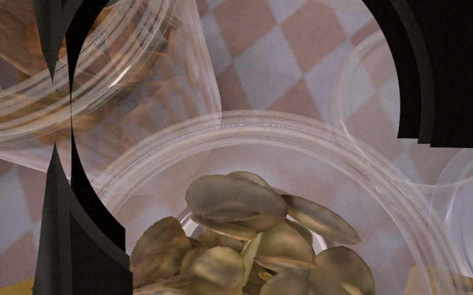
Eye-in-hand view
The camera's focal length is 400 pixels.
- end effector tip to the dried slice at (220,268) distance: 3 centimeters
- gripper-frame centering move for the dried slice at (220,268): left by 1 centimeter, down by 2 centimeters
